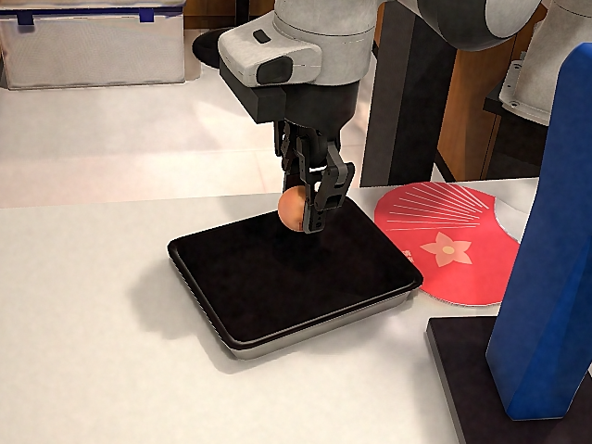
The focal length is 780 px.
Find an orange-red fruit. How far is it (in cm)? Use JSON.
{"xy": [296, 196], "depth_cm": 77.3}
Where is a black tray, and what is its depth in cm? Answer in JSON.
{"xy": [306, 291], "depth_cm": 86.0}
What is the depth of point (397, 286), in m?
0.88
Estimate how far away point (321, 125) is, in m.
0.69
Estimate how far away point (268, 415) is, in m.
0.73
